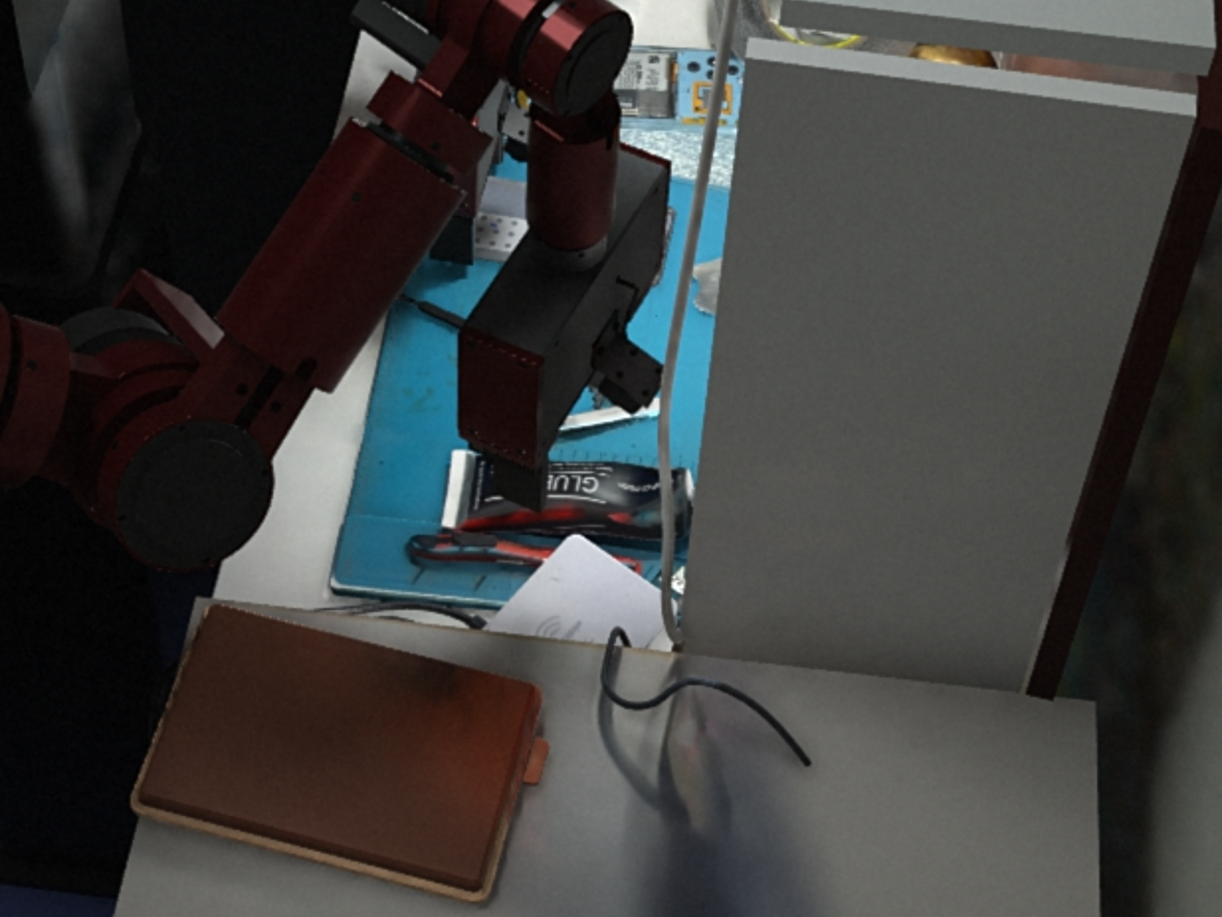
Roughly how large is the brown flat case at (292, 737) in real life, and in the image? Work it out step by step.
Actual size: about 18.4 cm
Opposite edges: (166, 704), (516, 798)
Apparent size = sqrt((516 - 166)^2 + (798 - 704)^2) = 362 px
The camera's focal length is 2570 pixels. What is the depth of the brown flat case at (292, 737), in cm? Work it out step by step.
Depth = focal length * actual size / apparent size = 2570 * 18.4 / 362 = 130.6 cm
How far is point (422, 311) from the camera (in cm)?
160.5
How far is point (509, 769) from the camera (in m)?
1.285
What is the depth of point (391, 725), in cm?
129.7
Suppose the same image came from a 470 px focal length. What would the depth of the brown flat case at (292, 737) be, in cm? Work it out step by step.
Depth = focal length * actual size / apparent size = 470 * 18.4 / 362 = 23.9 cm
